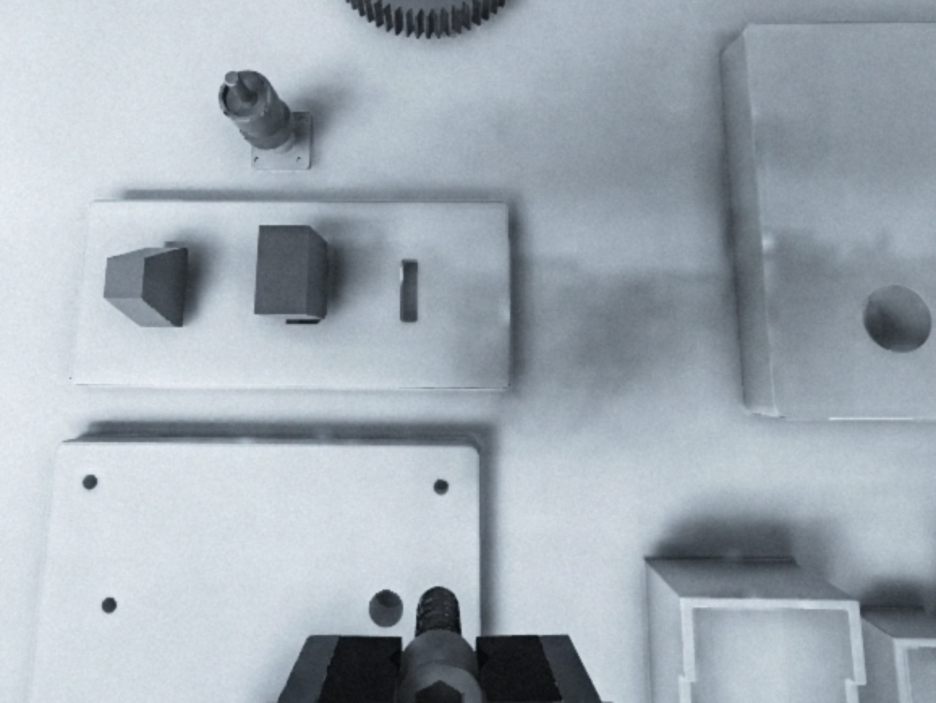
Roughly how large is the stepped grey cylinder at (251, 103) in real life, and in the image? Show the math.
Actual size ≈ 2.2 cm
Edges: (227, 73), (283, 143)
Size in the image = sqrt((283 - 227)^2 + (143 - 73)^2) = 90 px
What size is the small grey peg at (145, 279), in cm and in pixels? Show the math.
Actual size ≈ 2.0 cm
Edges: (145, 247), (145, 327)
Size in the image = 327 - 247 = 80 px
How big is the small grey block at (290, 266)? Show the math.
Actual size ≈ 2.2 cm
Edges: (290, 225), (290, 318)
Size in the image = 318 - 225 = 93 px
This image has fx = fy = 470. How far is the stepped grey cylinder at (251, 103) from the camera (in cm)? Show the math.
Distance from the camera = focal length * actual size / size in the image = 470 * 2.2 / 90 = 11.5 cm
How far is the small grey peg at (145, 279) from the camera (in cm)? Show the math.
Distance from the camera = focal length * actual size / size in the image = 470 * 2.0 / 80 = 11.8 cm
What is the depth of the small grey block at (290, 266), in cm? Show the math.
Distance from the camera = focal length * actual size / size in the image = 470 * 2.2 / 93 = 11.1 cm
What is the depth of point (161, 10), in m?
0.14
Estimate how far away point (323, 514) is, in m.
0.12
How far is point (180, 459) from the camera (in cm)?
12.0
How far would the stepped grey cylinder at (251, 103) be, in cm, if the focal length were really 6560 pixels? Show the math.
Distance from the camera = focal length * actual size / size in the image = 6560 * 2.2 / 90 = 160.4 cm
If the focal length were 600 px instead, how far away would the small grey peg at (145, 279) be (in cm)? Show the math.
Distance from the camera = focal length * actual size / size in the image = 600 * 2.0 / 80 = 15.0 cm
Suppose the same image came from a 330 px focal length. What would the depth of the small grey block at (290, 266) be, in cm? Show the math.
Distance from the camera = focal length * actual size / size in the image = 330 * 2.2 / 93 = 7.8 cm
